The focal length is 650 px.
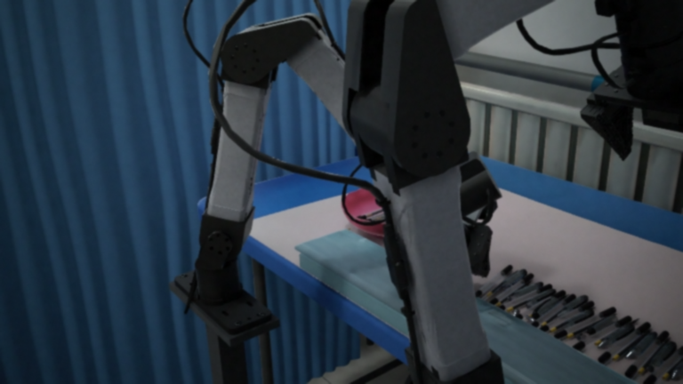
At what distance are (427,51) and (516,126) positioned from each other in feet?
4.02

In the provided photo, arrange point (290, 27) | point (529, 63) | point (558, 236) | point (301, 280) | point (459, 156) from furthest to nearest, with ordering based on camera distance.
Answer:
point (529, 63), point (558, 236), point (301, 280), point (290, 27), point (459, 156)

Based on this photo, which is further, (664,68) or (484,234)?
(484,234)

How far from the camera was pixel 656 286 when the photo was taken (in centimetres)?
101.3

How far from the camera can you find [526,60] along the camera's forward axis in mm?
1603

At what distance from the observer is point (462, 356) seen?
55.7 centimetres

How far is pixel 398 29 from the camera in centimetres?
42.7

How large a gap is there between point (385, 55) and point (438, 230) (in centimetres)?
14.8

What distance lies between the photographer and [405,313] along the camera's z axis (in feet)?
1.81

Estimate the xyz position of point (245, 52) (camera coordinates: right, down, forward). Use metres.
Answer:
(-0.119, -0.174, 0.805)

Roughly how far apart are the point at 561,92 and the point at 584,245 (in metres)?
0.52

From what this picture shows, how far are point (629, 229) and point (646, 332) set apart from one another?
37.2cm

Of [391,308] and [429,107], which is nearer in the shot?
[429,107]

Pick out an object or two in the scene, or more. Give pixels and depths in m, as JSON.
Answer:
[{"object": "pen cap", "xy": [605, 324], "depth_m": 0.900}, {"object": "clear pen barrel", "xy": [503, 273], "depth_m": 1.052}, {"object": "white radiator", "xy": [533, 103], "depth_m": 1.532}]

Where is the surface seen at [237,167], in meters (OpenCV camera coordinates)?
(-0.141, -0.033, 0.883)

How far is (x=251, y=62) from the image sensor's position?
809mm

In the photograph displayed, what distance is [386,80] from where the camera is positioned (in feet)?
1.47

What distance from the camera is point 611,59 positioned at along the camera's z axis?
55.99 inches
